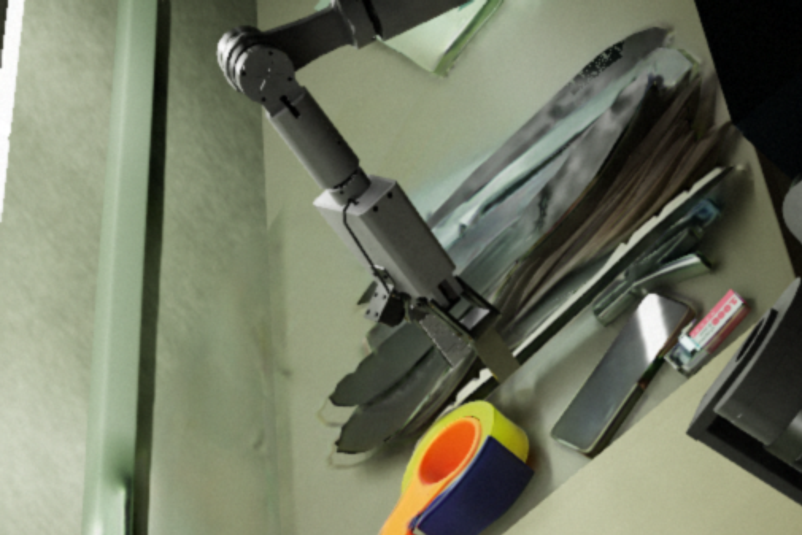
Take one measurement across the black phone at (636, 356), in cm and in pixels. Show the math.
Physical size ≈ 16.3 cm
Edge pixels: (570, 449), (676, 300)
Apparent size = sqrt((676 - 570)^2 + (449 - 300)^2) = 183 px
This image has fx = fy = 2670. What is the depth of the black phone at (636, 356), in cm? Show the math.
Depth = focal length * physical size / apparent size = 2670 * 16.3 / 183 = 237.8 cm
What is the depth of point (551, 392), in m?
2.442
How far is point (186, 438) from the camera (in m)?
2.825
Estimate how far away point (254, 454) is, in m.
2.920
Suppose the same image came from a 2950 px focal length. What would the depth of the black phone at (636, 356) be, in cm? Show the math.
Depth = focal length * physical size / apparent size = 2950 * 16.3 / 183 = 262.8 cm
